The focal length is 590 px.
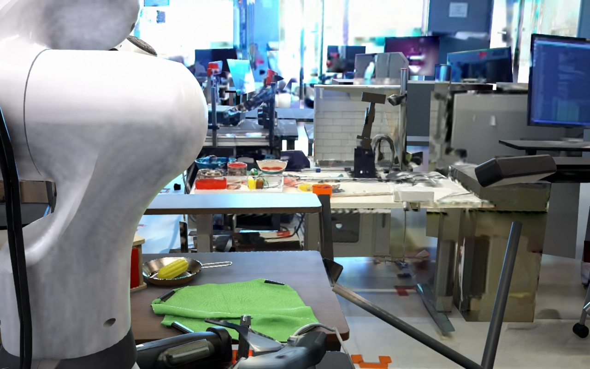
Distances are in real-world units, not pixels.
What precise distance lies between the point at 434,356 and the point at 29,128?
222.6cm

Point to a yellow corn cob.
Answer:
[169, 271]

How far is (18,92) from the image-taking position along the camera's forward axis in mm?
446

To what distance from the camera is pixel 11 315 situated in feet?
1.60

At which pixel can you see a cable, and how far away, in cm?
(335, 329), 78.8 cm

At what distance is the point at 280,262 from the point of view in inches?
55.83

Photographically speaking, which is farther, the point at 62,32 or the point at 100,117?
the point at 62,32

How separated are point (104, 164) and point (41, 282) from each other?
0.363 feet

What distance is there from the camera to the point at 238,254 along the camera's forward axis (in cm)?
146.8

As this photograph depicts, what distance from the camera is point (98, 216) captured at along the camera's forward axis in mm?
469

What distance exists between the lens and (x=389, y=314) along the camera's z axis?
0.72m

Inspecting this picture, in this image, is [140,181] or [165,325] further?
[165,325]

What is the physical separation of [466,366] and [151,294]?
2.382 feet

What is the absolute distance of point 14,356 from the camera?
0.49 metres

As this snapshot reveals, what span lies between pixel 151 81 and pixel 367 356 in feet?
6.96

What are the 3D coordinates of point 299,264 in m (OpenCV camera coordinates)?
(0.011, 0.189, 1.405)

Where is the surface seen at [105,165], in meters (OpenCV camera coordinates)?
(-0.145, -0.015, 0.454)

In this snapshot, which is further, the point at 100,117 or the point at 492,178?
the point at 492,178

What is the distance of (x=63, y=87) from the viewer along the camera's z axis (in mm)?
447
